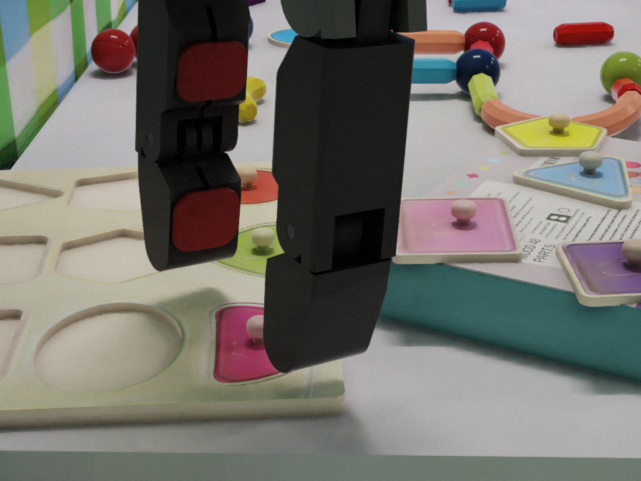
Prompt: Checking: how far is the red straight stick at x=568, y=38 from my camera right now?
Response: 1095 millimeters

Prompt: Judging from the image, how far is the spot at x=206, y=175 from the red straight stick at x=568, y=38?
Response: 580 millimeters

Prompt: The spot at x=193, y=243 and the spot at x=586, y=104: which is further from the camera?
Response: The spot at x=586, y=104

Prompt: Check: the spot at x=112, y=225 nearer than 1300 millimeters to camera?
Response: Yes

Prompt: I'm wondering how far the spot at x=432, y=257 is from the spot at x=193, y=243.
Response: 114 millimeters

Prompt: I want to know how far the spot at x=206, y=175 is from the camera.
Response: 601 millimeters

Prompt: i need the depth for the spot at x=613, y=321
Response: 563 millimeters

